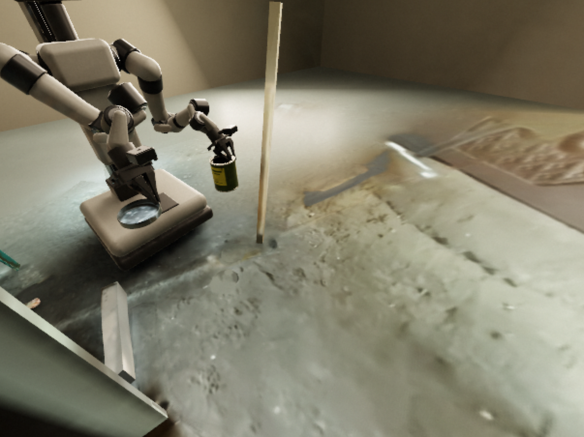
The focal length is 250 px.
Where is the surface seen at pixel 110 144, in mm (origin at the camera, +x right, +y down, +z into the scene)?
(-401, -158, 458)

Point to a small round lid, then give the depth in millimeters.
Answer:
[133,211], 521 millimeters

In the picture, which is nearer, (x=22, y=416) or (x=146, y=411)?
(x=22, y=416)

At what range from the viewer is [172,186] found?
1.193m

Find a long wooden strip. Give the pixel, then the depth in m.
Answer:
[268, 108], 0.819 m

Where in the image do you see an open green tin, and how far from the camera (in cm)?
[227, 172], 92.1 cm

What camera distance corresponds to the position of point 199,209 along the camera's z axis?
115.2 cm

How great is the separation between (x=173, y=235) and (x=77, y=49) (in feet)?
2.451

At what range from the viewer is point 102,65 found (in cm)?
70.8

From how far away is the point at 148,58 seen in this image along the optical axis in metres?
0.783

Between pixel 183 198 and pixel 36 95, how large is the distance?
2.048ft

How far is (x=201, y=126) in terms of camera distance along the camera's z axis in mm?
867

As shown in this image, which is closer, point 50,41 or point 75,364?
point 75,364

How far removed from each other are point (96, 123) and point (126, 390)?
709 mm

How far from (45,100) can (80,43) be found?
228mm

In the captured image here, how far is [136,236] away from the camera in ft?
3.082

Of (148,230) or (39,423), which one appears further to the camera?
(148,230)

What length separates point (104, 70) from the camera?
717mm

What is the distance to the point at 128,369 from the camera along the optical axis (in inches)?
25.93

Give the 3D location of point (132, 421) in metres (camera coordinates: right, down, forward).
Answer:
(-0.393, 0.467, 0.532)
